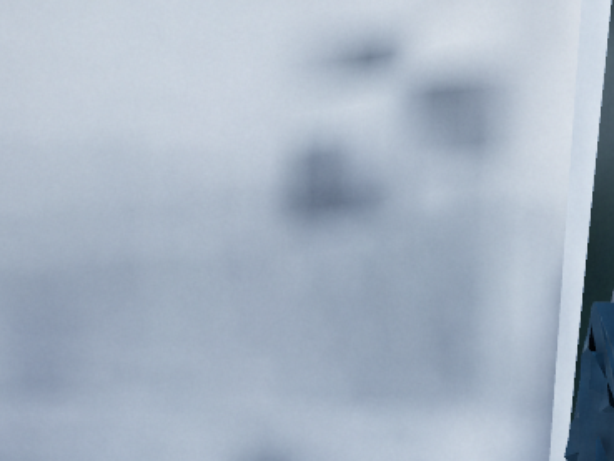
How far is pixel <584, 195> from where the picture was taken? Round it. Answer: Roughly 0.20 m.
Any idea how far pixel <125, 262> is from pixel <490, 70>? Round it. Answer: Roughly 0.04 m.
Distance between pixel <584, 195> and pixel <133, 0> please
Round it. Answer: Roughly 0.07 m.
